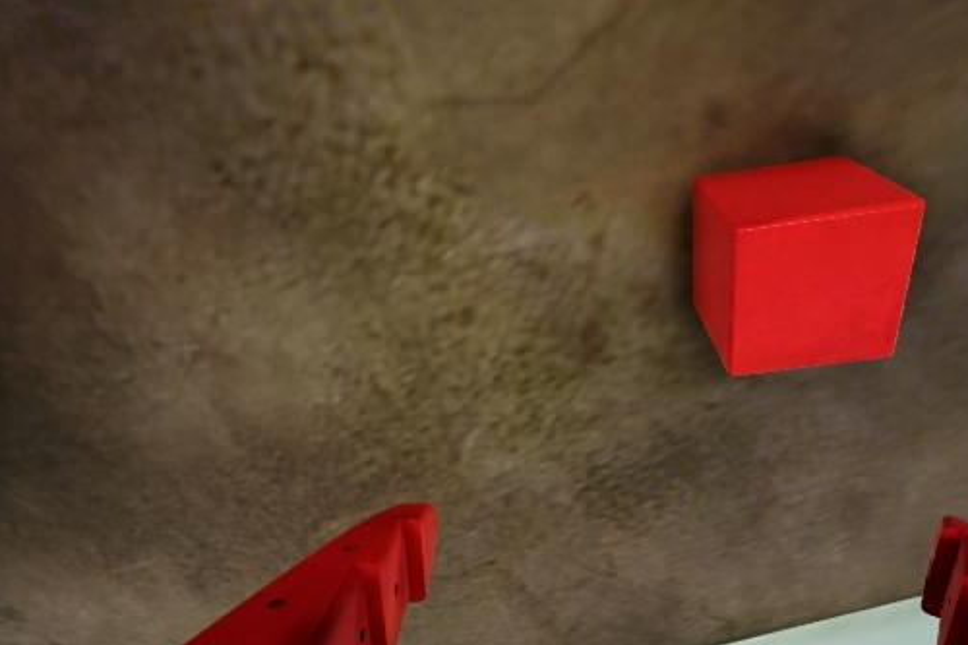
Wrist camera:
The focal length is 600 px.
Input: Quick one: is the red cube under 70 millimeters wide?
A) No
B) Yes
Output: B)
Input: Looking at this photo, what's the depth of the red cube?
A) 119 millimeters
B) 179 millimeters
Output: A)
